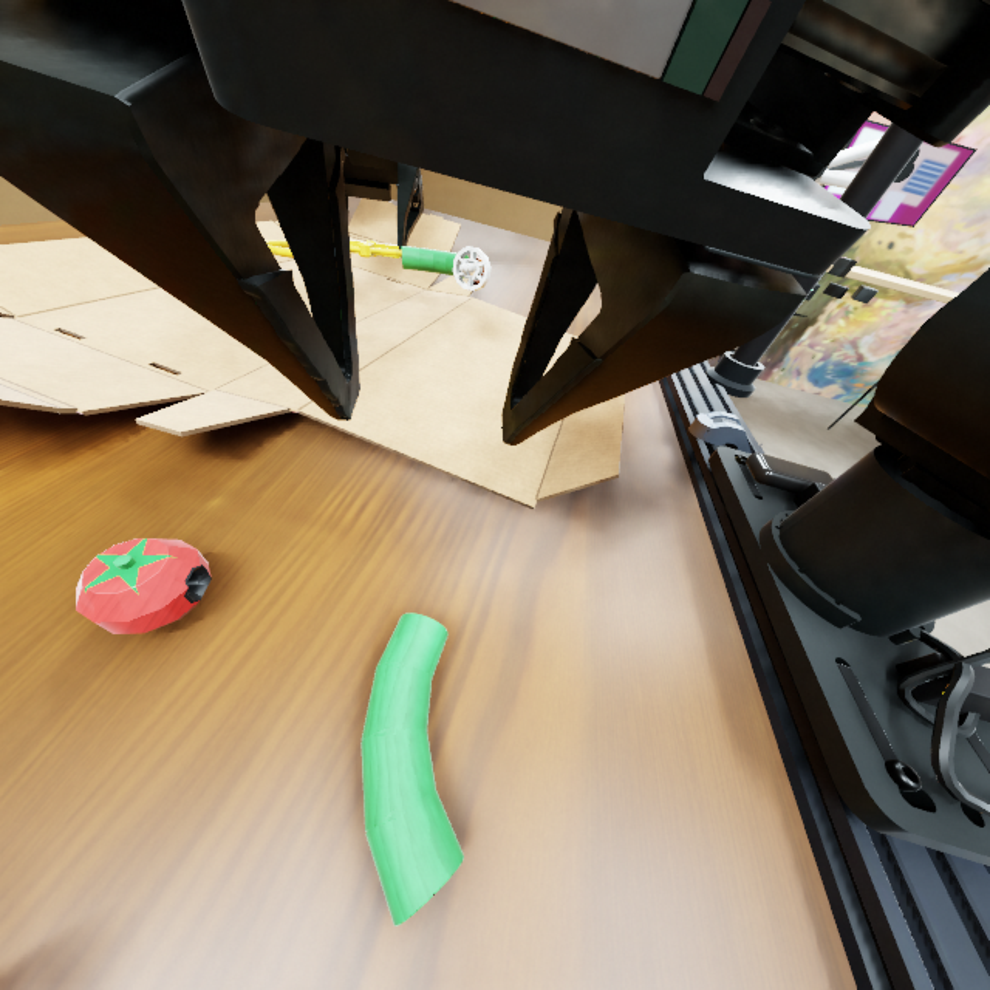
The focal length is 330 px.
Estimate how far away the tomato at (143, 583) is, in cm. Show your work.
Real size ≈ 3.4 cm
Endpoints: (143, 538), (143, 632)
Size in pixels = 632 - 538 = 94 px
Depth = focal length · real size / size in pixels = 330 · 3.4 / 94 = 11.9 cm
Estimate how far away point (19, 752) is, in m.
0.101
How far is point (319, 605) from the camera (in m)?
0.147
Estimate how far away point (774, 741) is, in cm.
14.2
